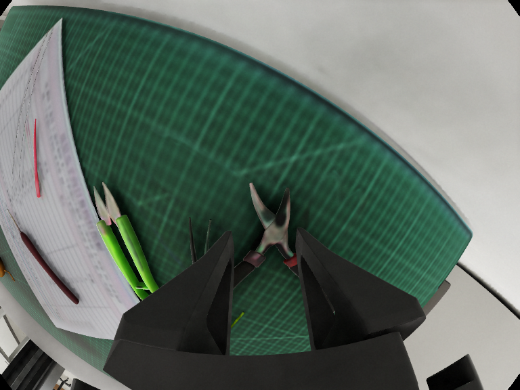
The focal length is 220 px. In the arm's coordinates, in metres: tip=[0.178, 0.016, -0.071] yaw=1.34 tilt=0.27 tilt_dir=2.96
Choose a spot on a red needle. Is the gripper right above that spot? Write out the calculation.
Red needle: at (36, 172)
Spot straight below the gripper: (264, 234)
Gap right in the image ≈ -0.188 m
Gap up in the image ≈ 0.050 m
Image right, in the arm's axes = (cos(yaw), sin(yaw)) = (cos(1.34), sin(1.34)) = (0.229, 0.973)
Image up, in the arm's axes = (-sin(yaw), cos(yaw)) = (-0.973, 0.229)
Move = gap right × image right + gap up × image up = -0.188 × (0.229, 0.973) + 0.050 × (-0.973, 0.229) = (-0.092, -0.171) m
New position = tip + move = (0.178, 0.016) + (-0.092, -0.171) = (0.086, -0.155) m
Length of the move = √((-0.092)² + (-0.171)²) = 0.194 m
Lined up (within 0.02 m)? 0.194 ≥ 0.02, so no
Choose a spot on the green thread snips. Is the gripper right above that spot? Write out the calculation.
Green thread snips: at (124, 227)
Spot straight below the gripper: (264, 234)
Gap right in the image ≈ -0.089 m
Gap up in the image ≈ 0.006 m
Image right, in the arm's axes = (cos(yaw), sin(yaw)) = (cos(1.34), sin(1.34)) = (0.229, 0.973)
Image up, in the arm's axes = (-sin(yaw), cos(yaw)) = (-0.973, 0.229)
Move = gap right × image right + gap up × image up = -0.089 × (0.229, 0.973) + 0.006 × (-0.973, 0.229) = (-0.026, -0.085) m
New position = tip + move = (0.178, 0.016) + (-0.026, -0.085) = (0.152, -0.069) m
Length of the move = √((-0.026)² + (-0.085)²) = 0.089 m
Lined up (within 0.02 m)? 0.089 ≥ 0.02, so no
